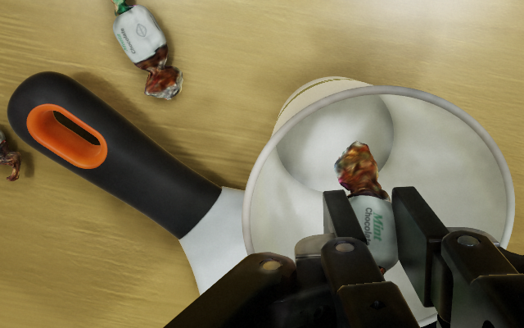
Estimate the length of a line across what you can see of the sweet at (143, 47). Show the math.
Physical size: about 2.0 cm
Endpoints: (127, 56), (165, 37)
Size in the image = sqrt((165 - 127)^2 + (56 - 37)^2) = 42 px
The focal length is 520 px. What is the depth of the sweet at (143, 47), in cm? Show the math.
Distance = focal length * physical size / size in the image = 520 * 2.0 / 42 = 24.8 cm
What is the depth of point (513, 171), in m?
0.28
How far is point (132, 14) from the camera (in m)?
0.24
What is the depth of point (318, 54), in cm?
25.9
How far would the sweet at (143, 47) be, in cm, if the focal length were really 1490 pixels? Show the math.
Distance = focal length * physical size / size in the image = 1490 * 2.0 / 42 = 71.0 cm
